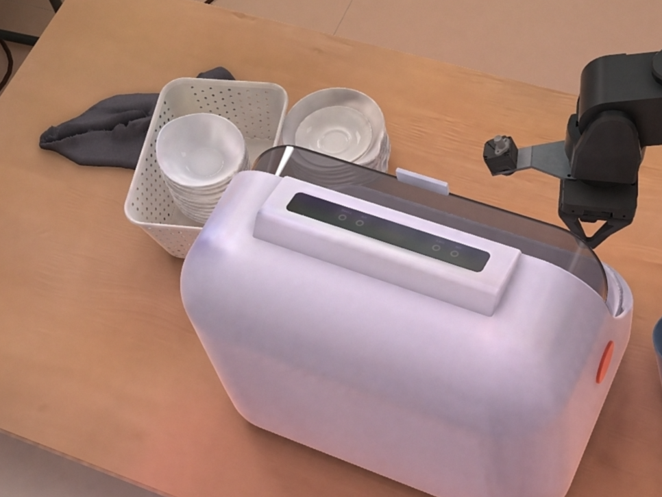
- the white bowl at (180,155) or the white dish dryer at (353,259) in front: the white dish dryer
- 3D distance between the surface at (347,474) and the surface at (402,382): 0.27m
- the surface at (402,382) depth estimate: 1.12m
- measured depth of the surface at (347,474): 1.36m
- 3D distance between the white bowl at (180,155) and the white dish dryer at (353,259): 0.40m
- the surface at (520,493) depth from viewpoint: 1.22m
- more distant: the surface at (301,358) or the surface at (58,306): the surface at (58,306)
